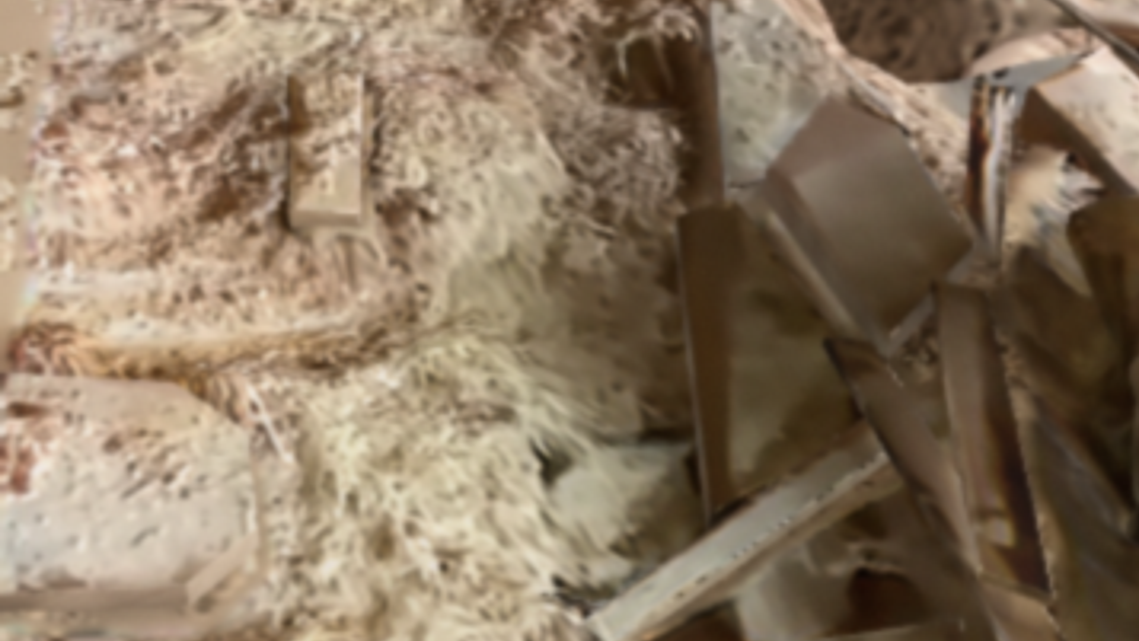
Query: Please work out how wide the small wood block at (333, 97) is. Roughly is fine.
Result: 4 centimetres
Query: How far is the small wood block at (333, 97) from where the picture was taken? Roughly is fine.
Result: 119 centimetres
